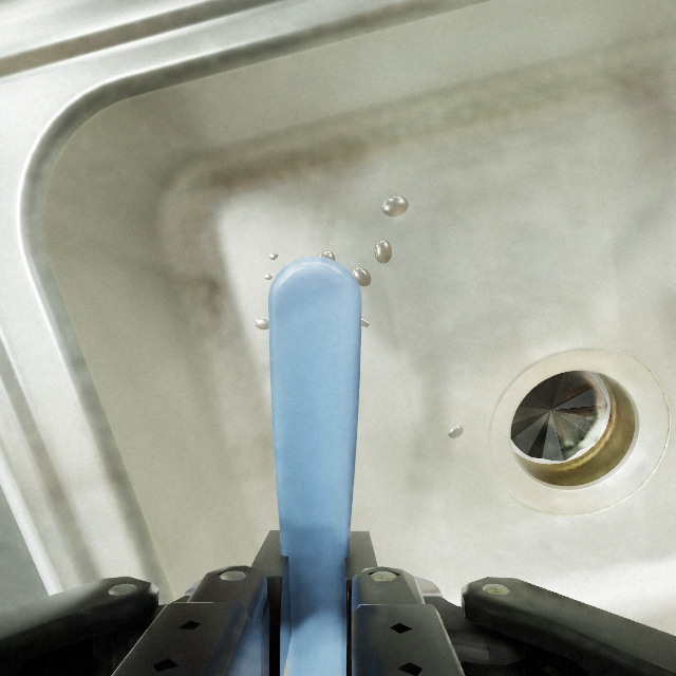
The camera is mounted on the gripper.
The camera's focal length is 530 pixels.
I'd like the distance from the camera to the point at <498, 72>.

26.7 centimeters

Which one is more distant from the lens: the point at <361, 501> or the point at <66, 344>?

the point at <361, 501>

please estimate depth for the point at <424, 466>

35.3 centimeters

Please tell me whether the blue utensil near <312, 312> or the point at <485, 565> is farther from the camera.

the point at <485, 565>

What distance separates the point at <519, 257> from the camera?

32.0 centimeters

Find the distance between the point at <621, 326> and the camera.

33.2 centimeters

